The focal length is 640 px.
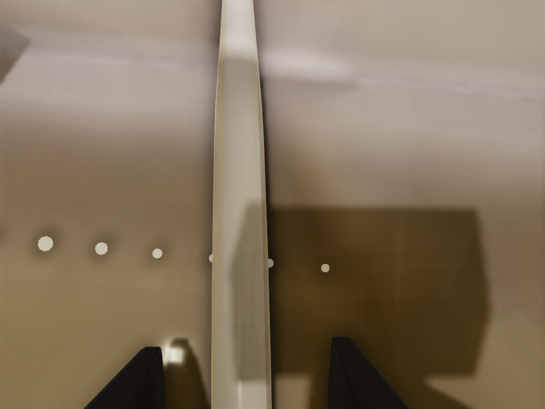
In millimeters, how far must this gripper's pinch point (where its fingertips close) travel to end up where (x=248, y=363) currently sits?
6

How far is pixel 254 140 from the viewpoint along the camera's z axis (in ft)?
0.412

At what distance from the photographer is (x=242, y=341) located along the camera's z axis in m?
0.118

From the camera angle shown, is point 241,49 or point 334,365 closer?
point 334,365

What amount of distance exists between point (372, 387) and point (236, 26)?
0.077m

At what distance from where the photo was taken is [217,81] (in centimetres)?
13.0

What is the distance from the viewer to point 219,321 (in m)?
0.120

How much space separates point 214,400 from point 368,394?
0.140ft

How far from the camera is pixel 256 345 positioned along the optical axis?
0.118 meters

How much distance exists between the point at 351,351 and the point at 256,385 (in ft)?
0.084

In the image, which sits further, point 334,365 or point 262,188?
point 262,188

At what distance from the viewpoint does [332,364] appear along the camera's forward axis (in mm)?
106

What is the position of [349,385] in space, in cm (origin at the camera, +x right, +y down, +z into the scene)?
(1.1, 2.5, 8.7)

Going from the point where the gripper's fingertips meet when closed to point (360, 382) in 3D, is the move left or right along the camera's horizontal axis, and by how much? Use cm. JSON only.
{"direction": "right", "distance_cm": 1.7}

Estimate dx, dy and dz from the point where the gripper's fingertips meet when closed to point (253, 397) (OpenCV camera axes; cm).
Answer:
(0.1, 0.6, 0.5)

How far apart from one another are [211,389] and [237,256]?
0.026 m

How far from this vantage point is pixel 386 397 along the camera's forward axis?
83 mm

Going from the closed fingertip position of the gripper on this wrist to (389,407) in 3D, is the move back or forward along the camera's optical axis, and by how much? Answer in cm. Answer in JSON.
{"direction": "back", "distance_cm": 3.1}

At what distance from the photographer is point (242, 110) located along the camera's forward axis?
0.126 meters

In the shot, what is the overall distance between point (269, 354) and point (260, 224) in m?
0.025

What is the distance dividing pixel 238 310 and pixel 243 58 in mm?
50

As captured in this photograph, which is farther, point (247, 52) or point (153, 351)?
point (247, 52)

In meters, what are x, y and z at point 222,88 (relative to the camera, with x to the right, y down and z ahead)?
(-0.010, -0.023, 0.128)

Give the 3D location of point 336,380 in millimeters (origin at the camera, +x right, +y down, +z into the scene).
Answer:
(10, 28, 100)

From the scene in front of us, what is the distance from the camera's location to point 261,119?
12.8cm
